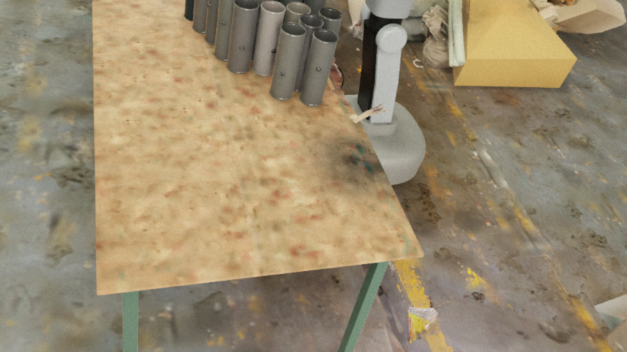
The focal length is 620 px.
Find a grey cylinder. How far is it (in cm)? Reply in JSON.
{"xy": [283, 83], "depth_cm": 218.3}
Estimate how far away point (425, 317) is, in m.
2.70
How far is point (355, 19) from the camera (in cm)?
461.3
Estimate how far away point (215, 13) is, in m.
2.32
